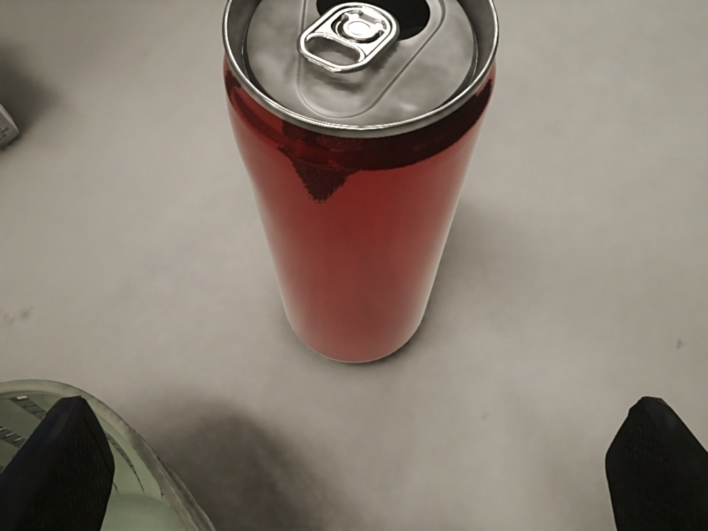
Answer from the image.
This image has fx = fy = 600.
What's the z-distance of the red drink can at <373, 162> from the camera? 4.4 inches
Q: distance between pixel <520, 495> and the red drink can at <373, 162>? 6.2 inches
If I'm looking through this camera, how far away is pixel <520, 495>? 8.6 inches
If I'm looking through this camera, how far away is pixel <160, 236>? 10.3 inches
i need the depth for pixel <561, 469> 8.7 inches
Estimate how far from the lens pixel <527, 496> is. 8.6 inches
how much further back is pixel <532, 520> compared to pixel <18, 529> 5.0 inches
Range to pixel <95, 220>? 10.5 inches
